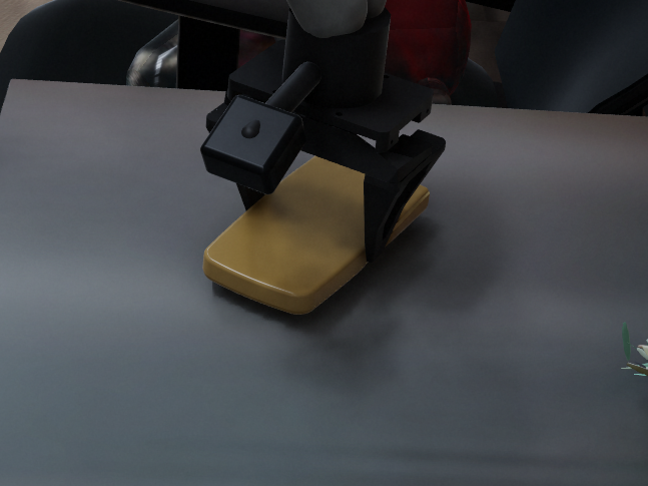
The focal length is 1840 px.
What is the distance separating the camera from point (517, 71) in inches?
76.89

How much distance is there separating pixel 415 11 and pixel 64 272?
75.4 centimetres

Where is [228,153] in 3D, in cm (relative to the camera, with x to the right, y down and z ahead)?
(-5.0, -4.6, 95.7)

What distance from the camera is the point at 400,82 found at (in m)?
1.050

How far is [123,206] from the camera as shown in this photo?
3.713 ft

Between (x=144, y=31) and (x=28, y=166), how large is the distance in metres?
0.829

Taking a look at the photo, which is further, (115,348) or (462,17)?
(462,17)

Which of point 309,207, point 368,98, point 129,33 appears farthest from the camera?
point 129,33

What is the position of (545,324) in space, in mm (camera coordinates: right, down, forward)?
(127, 47, 1055)

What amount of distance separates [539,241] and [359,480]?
26.7 centimetres

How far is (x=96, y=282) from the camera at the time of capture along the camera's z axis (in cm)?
105.9

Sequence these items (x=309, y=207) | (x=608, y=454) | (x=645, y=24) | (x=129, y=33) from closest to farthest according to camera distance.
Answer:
(x=608, y=454)
(x=309, y=207)
(x=645, y=24)
(x=129, y=33)

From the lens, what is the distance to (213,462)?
928 millimetres

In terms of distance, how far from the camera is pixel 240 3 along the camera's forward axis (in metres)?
1.500

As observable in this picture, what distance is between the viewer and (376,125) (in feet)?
3.295

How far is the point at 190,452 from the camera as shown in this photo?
933 millimetres

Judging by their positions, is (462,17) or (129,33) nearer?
(462,17)

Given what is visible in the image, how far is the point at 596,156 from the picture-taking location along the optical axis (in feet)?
4.038

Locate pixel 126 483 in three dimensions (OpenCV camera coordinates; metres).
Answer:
(-0.097, 0.119, 0.909)

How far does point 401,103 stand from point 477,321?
13.3 centimetres

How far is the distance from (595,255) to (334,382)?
218 mm

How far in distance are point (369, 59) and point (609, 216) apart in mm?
237

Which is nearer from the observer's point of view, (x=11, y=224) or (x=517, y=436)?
(x=517, y=436)
